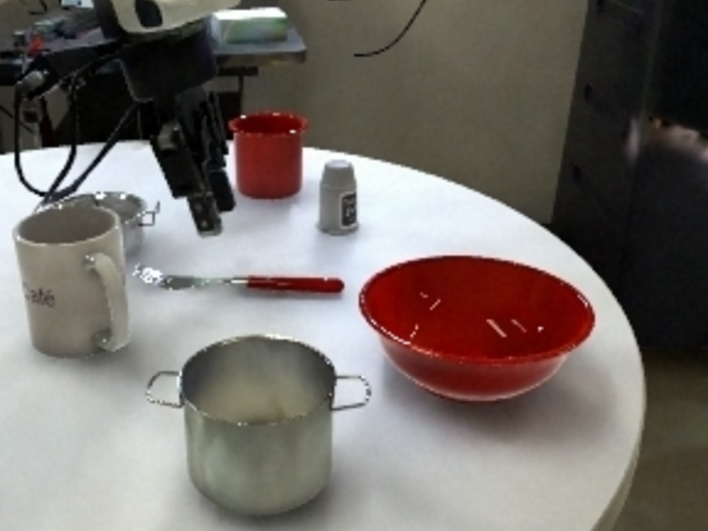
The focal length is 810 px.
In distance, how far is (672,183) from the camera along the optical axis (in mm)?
1777

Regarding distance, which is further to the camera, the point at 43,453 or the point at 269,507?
the point at 43,453

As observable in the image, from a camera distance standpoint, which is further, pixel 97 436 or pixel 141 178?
pixel 141 178

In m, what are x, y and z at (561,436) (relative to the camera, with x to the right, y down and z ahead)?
(0.134, 0.111, 0.559)

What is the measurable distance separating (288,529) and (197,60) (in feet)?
1.169

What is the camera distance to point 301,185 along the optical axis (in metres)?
0.946

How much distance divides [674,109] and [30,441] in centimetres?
152.0

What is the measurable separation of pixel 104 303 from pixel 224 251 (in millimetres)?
205

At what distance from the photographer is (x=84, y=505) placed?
0.477m

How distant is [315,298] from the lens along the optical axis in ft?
2.356

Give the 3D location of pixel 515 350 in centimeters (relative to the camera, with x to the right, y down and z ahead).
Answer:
(12.0, 6.3, 63.8)

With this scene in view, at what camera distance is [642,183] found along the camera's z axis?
1.778m

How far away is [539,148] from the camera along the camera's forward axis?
2435 mm

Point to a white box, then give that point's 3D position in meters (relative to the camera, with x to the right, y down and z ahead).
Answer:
[239, 23], at (-0.171, -0.362, 1.181)

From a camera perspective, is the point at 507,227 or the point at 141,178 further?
the point at 141,178

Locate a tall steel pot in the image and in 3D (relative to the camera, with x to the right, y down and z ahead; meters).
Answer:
(276, 441), at (-0.044, 0.097, 0.453)

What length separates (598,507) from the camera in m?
0.500

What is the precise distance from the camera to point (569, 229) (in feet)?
7.403

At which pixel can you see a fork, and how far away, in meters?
(239, 281), 0.725 meters

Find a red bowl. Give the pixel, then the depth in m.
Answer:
(448, 335), 0.657 m

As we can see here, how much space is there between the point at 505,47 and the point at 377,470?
1972 millimetres
